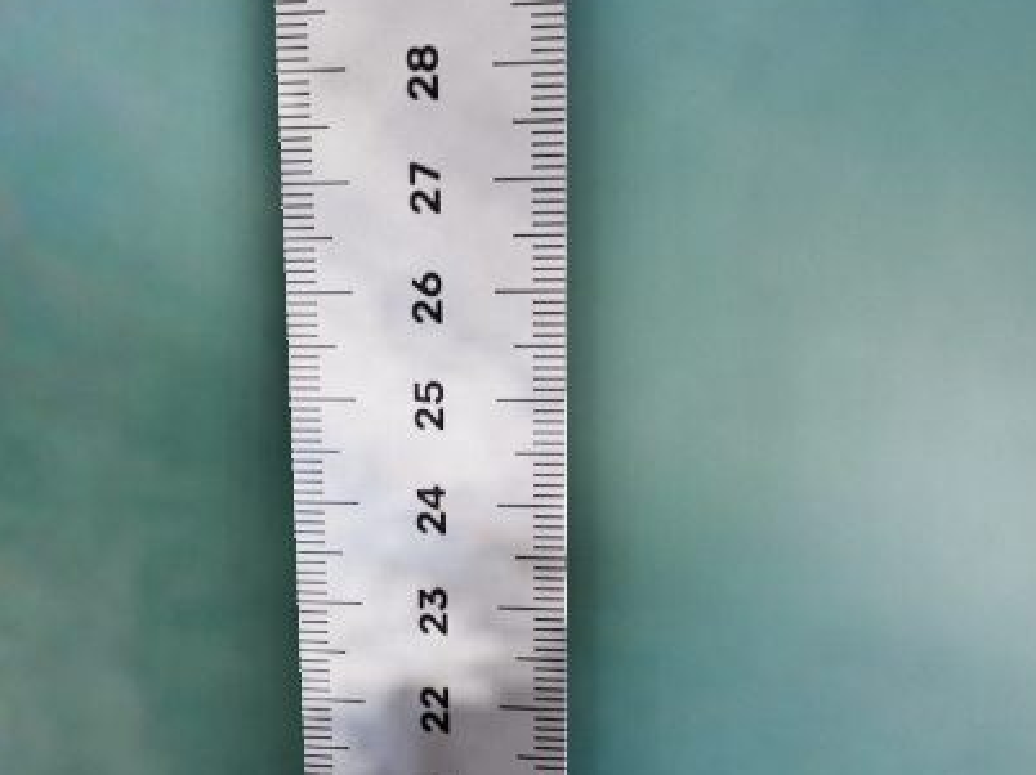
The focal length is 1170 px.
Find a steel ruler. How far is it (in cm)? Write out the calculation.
Position in the image: (398, 603)
Endpoints: (293, 502), (566, 502)
Apparent span = 566 - 293 = 273 px
True span ~ 2.7 cm
Distance = focal length * true span / apparent span = 1170 * 2.7 / 273 = 11.6 cm
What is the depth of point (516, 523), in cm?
11.1
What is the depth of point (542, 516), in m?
0.110
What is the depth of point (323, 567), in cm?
11.4
